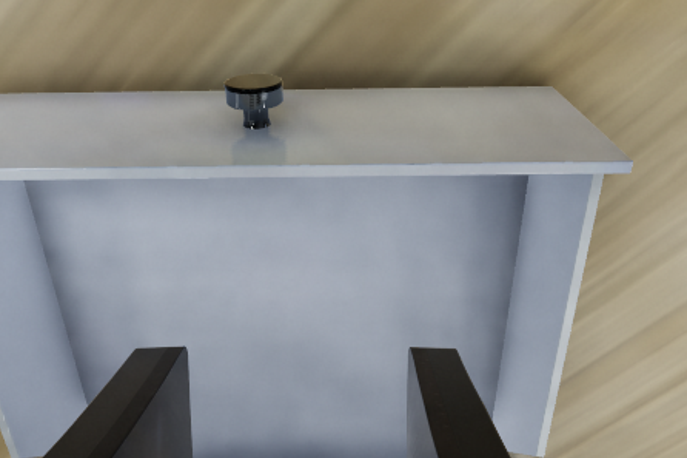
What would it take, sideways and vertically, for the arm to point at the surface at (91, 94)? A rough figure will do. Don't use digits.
Left: six centimetres, up: five centimetres
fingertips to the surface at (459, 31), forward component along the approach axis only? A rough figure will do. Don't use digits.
Nine centimetres
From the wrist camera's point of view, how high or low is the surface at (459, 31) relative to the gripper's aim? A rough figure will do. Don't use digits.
Up: seven centimetres
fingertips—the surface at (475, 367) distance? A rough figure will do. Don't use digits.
Fourteen centimetres
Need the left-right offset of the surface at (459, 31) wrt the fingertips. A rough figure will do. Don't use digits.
Right: four centimetres
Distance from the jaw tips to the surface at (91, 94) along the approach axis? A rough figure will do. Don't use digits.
Nine centimetres
